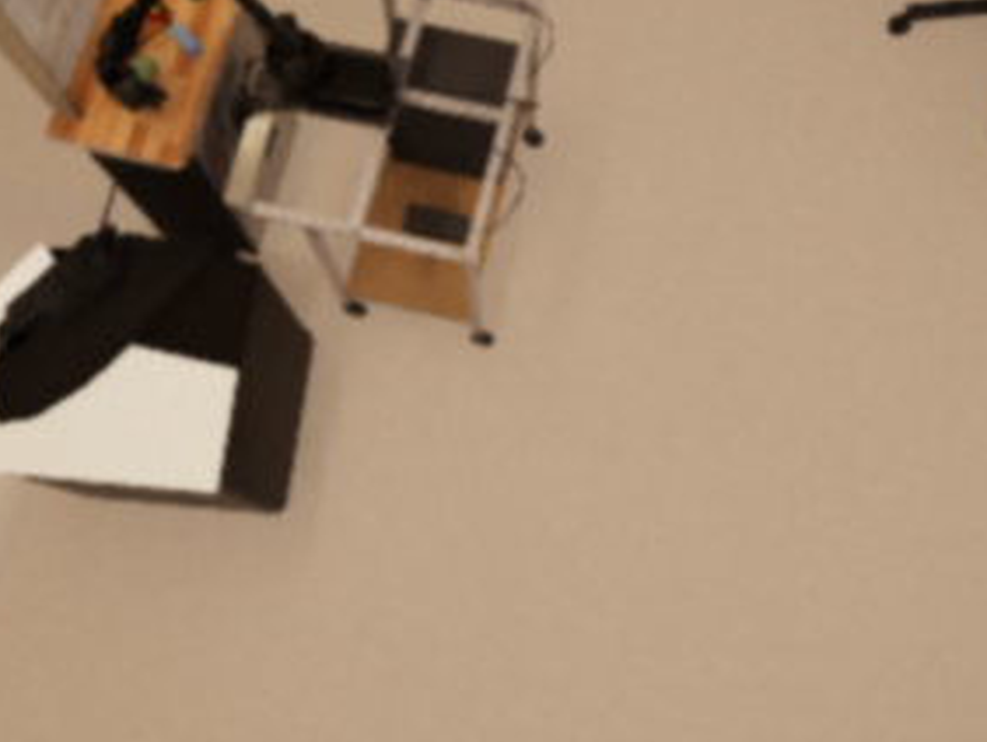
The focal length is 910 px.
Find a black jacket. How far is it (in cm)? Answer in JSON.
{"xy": [71, 334], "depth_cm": 155.3}
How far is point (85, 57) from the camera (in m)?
1.669
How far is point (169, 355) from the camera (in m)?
1.576
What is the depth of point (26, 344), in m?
1.550
